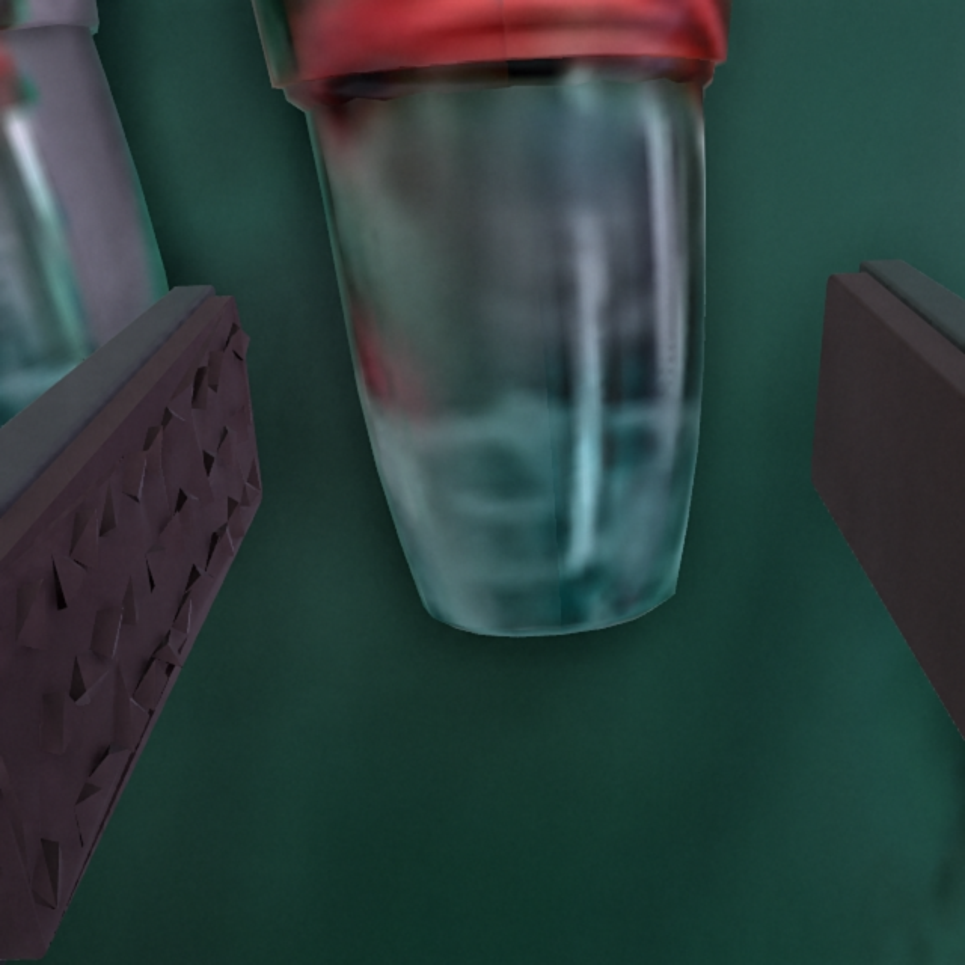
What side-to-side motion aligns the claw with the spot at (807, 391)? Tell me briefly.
It's 3.1 cm to the right.
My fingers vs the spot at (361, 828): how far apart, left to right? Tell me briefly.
Roughly 2.0 cm to the left for the spot at (361, 828).
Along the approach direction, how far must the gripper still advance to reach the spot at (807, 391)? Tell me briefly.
Around 2.6 cm forward.
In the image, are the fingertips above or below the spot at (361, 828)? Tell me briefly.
In the image, the fingertips are above the spot at (361, 828).
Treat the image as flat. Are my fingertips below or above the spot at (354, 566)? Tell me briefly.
In the image, the fingertips are above the spot at (354, 566).
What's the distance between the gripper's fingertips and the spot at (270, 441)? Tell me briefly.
Estimated at 4.1 cm.
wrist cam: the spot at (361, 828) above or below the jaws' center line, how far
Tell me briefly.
I'd say 6.0 cm down.
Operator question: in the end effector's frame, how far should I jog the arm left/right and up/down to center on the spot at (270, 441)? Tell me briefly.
Go 3.0 cm to the left and 1.5 cm down.
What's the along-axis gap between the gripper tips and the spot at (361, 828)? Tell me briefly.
Close to 1.1 cm.
